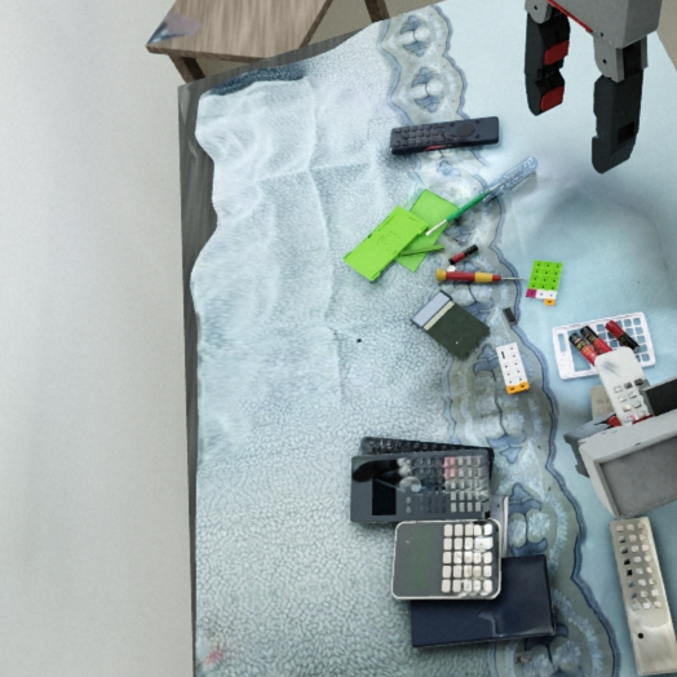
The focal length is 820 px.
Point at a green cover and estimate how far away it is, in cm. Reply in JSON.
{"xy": [398, 235], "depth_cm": 114.8}
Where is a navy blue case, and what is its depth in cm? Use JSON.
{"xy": [521, 610], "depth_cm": 84.7}
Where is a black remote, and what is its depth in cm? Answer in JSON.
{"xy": [489, 129], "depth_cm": 120.2}
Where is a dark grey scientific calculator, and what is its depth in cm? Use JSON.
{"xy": [420, 482], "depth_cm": 92.9}
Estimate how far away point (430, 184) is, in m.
1.192
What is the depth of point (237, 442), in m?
1.040
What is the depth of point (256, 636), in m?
0.909
